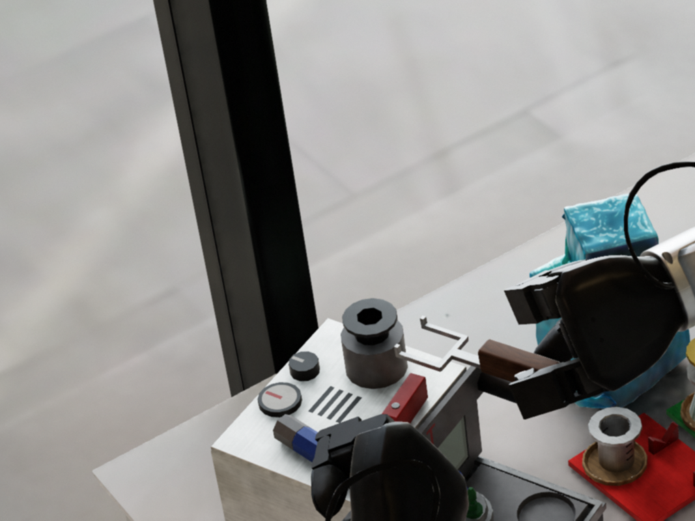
I'd like to know the distance between the beaker located at x=615, y=429 and the dark grey flanged cylinder located at x=368, y=320. (in centimetres) Round it. 22 centimetres
Depth estimate for the lifter located at x=490, y=352, please. (in centimetres) Round it. 163 centimetres
Tell me the distance from the camera to the spot at x=285, y=361. (in centimetres) Round it. 194 centimetres
Length of the straight line joining the spot at x=532, y=373 and the spot at x=285, y=361 (centimetres)? Round it. 41 centimetres
The lifter located at x=490, y=352 to the red station located at x=667, y=462, how far (centimetres)? Round it. 22 centimetres
What distance is the dark grey flanged cylinder located at x=368, y=320 from the camera at (centimetres)? Round it. 171 centimetres
what is distance of the spot at x=390, y=439 to the camera
(in centimetres) Round it. 144 centimetres
How long would a straight line from the spot at x=327, y=377 to the spot at x=390, y=439 be (centimetres)? Round it. 28 centimetres
